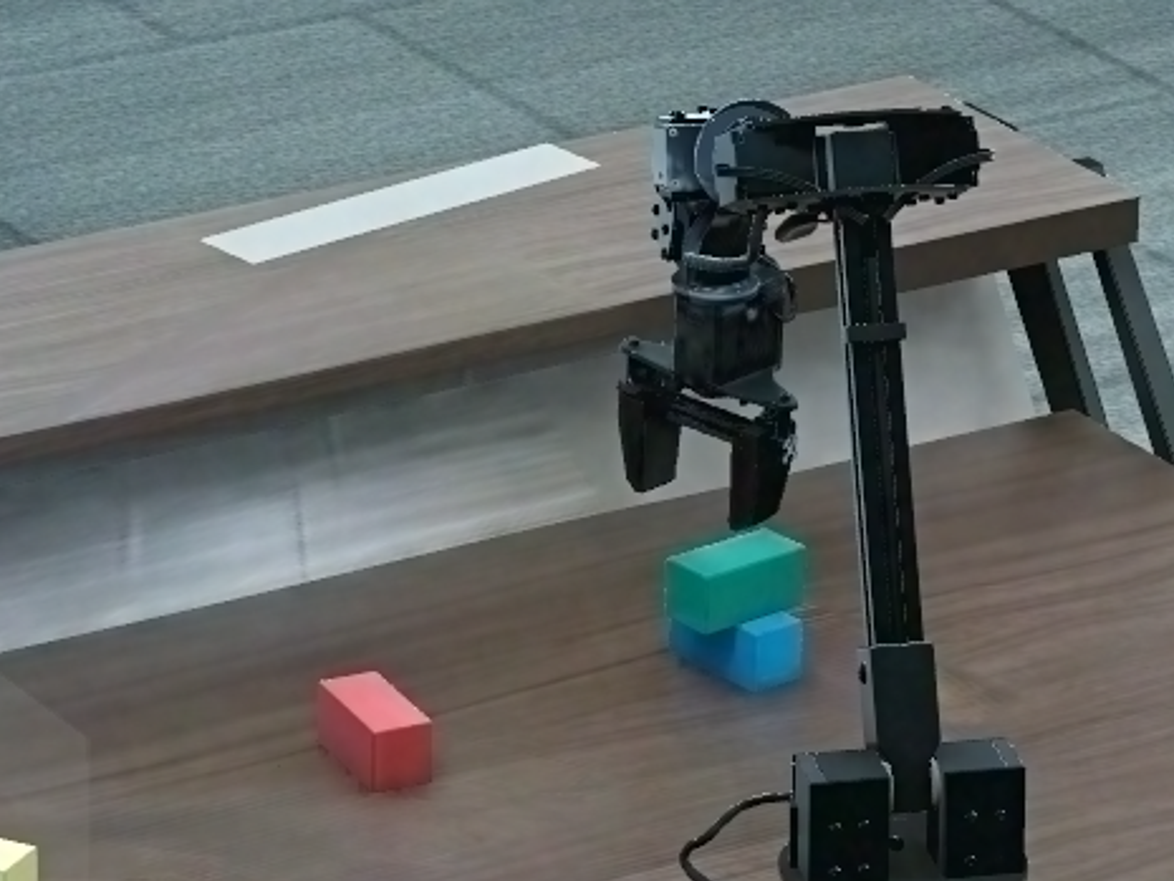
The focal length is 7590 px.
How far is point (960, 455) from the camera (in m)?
3.705
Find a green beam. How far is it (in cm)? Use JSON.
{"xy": [771, 564], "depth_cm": 343.4}
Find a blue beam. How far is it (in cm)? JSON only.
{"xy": [758, 644], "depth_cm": 342.7}
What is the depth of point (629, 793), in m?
3.333
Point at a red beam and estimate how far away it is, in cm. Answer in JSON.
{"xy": [385, 743], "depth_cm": 331.2}
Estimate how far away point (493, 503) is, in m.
3.591
